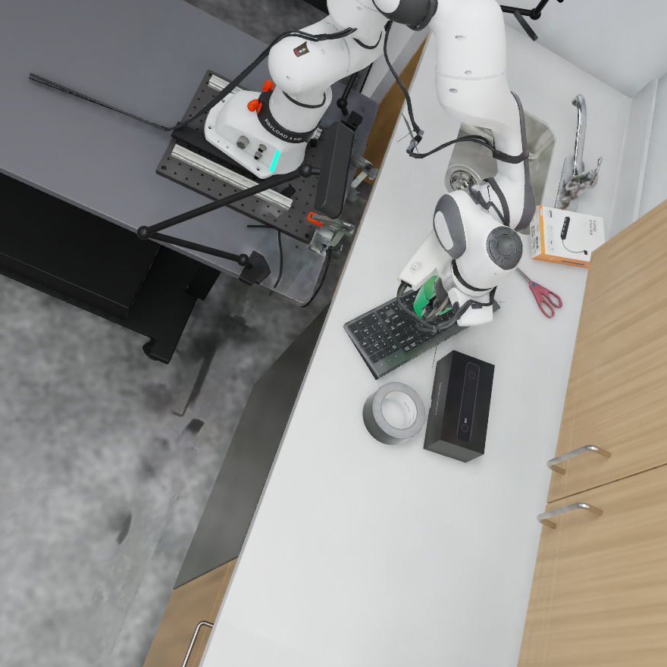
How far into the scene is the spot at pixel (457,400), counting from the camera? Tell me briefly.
I'd say 1.71m.
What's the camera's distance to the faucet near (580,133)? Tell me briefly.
It's 2.08m away.
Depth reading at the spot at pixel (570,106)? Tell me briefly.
Its depth is about 2.27m.
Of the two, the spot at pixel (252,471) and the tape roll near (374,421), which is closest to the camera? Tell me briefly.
That would be the tape roll near (374,421).
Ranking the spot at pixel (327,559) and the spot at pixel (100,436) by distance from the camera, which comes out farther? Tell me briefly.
It's the spot at pixel (100,436).
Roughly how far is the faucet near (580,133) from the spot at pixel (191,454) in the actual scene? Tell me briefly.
It's about 1.37m.
